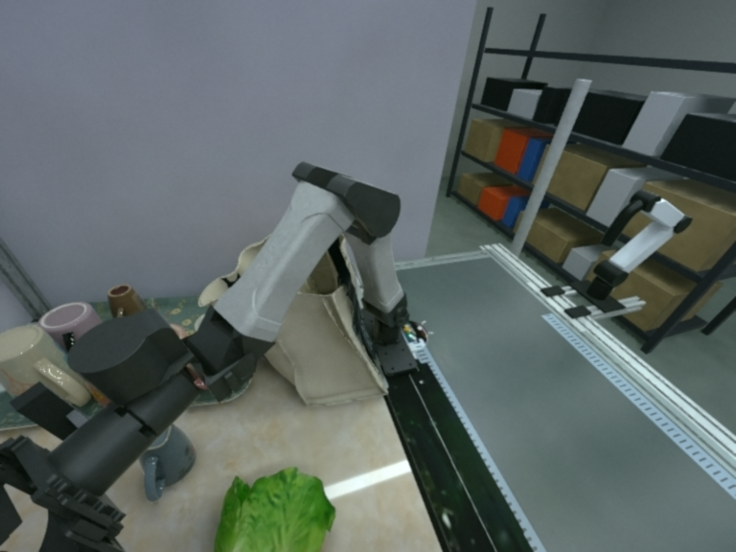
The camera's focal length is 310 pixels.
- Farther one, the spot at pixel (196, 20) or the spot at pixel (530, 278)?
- The spot at pixel (530, 278)
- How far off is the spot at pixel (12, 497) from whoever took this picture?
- About 0.449m
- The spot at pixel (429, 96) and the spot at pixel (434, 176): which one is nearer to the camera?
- The spot at pixel (429, 96)
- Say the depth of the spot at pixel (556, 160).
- About 1.119m
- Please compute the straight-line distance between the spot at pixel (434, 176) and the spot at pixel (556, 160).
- About 0.557m
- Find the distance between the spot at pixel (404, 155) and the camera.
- About 0.820m
